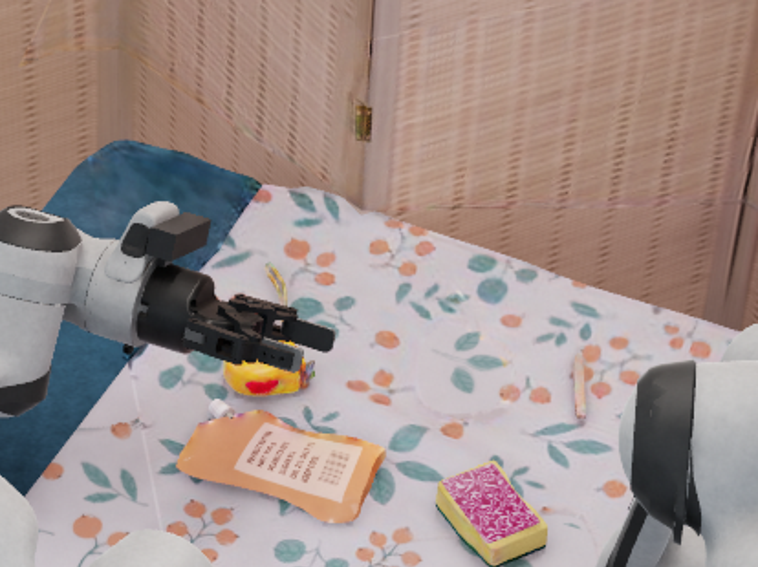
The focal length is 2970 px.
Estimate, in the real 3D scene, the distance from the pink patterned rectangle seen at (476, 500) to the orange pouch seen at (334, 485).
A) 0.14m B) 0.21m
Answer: A
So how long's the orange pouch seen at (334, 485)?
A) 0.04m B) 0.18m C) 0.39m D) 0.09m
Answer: B
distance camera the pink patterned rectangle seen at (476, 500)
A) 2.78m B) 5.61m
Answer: A
